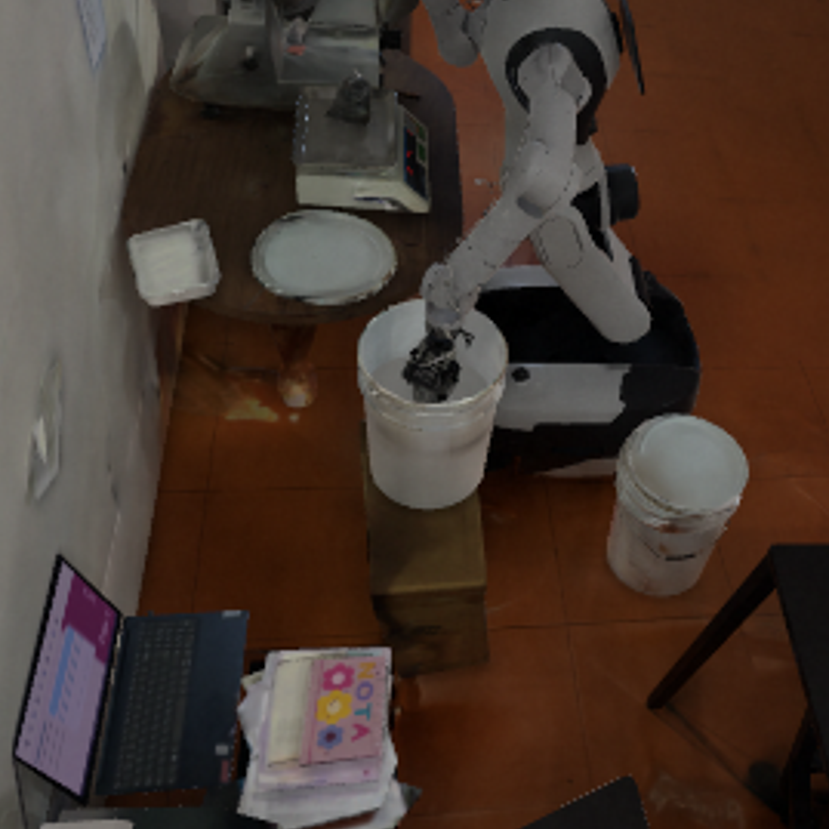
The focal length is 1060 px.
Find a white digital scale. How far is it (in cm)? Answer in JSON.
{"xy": [325, 189], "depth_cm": 242.9}
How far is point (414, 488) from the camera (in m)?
2.281
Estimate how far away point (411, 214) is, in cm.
250.4
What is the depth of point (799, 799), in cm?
229.3
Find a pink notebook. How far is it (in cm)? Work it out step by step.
Pixel: (340, 694)
Edges: (341, 760), (346, 660)
Size in pixels = sqrt((346 - 341)^2 + (760 - 660)^2) = 100 px
Real size: about 18.9 cm
Distance = focal length * real size / size in pixels = 1060 * 18.9 / 100 = 200.3 cm
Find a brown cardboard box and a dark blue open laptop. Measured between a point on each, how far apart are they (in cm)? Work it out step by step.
Brown cardboard box: pixel (426, 633), depth: about 236.0 cm
Dark blue open laptop: pixel (146, 741), depth: about 189.6 cm
Difference in the image plane: about 44.8 cm
Depth difference = 236.0 - 189.6 = 46.4 cm
Total distance = sqrt(difference in the image plane^2 + depth difference^2) = sqrt(44.8^2 + 46.4^2) = 64.5 cm
